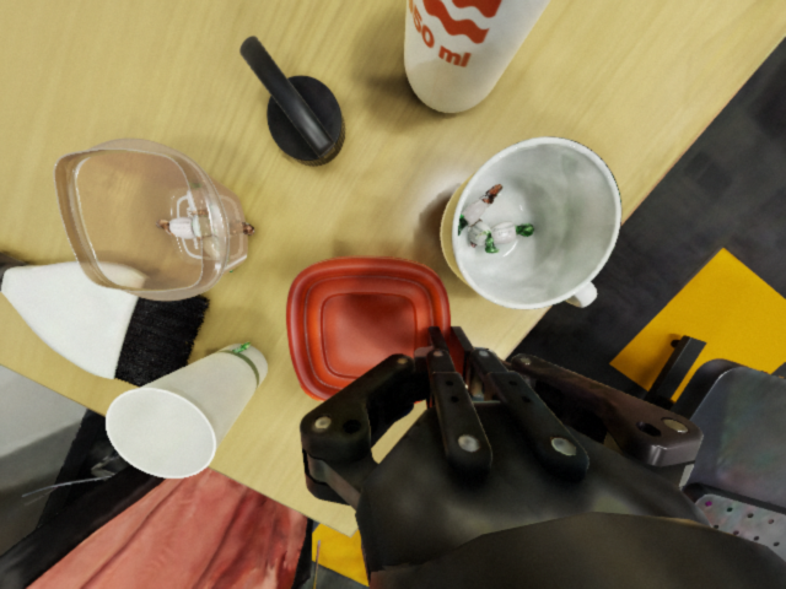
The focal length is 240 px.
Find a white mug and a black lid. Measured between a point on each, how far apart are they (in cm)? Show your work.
White mug: at (561, 264), depth ≈ 21.4 cm
Black lid: at (313, 133), depth ≈ 18.6 cm
Offset in the image plane ≈ 23.2 cm
Depth offset = 21.4 − 18.6 = 2.8 cm
Distance = √(offset in the image plane² + depth offset²) = √(23.2² + 2.8²) = 23.4 cm
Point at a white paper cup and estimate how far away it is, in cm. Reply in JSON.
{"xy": [161, 412], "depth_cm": 23.3}
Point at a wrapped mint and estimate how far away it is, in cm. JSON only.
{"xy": [181, 223], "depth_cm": 24.5}
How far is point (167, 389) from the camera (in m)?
0.188
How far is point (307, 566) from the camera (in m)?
0.528
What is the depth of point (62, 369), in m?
0.305
